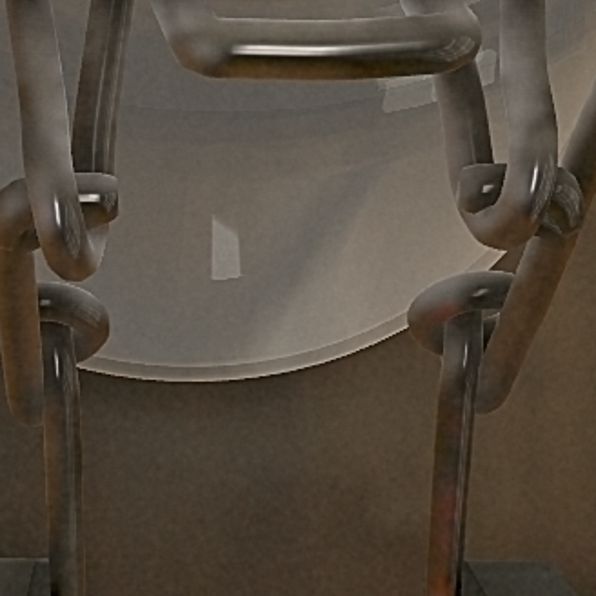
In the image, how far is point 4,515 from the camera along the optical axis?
0.402ft

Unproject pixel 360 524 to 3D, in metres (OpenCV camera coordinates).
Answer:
(0.005, 0.020, 0.126)

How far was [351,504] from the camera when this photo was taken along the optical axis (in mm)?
126

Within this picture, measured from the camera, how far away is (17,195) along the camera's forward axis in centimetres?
5.6

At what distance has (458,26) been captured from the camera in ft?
0.15

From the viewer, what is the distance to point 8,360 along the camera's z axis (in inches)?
2.61

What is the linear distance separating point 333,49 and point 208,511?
8.5 centimetres

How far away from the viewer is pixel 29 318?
0.206 feet

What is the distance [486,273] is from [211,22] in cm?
3.0

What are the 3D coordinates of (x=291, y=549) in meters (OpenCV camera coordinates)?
(-0.001, 0.022, 0.125)

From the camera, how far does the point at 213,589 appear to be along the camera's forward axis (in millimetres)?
123

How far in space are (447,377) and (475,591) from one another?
0.58 inches

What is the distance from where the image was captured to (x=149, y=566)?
123 mm

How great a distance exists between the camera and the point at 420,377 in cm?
13.1

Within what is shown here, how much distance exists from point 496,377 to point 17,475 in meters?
0.06

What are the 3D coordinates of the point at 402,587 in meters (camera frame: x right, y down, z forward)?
(0.009, 0.025, 0.125)
